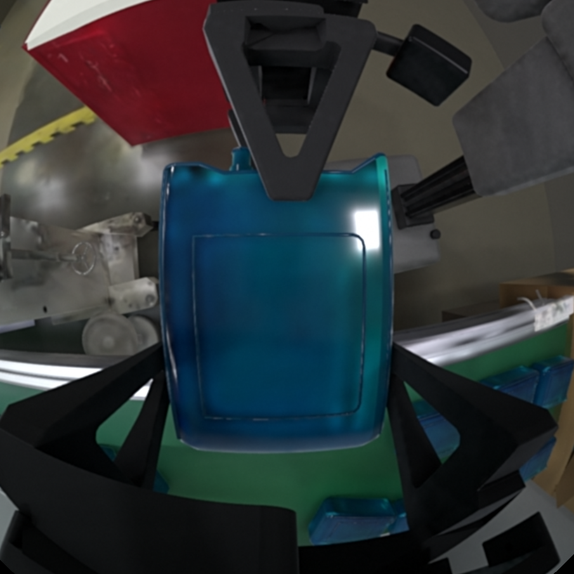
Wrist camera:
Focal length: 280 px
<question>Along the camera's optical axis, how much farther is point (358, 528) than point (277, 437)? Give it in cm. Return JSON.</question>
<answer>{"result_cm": 20.9}</answer>
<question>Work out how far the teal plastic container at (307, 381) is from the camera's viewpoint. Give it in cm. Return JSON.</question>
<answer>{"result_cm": 9.7}</answer>
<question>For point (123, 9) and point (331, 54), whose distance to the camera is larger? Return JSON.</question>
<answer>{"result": "point (123, 9)"}</answer>
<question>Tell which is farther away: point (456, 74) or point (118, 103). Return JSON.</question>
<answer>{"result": "point (118, 103)"}</answer>
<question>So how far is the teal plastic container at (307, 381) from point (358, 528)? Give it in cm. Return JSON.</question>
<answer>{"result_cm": 41.4}</answer>
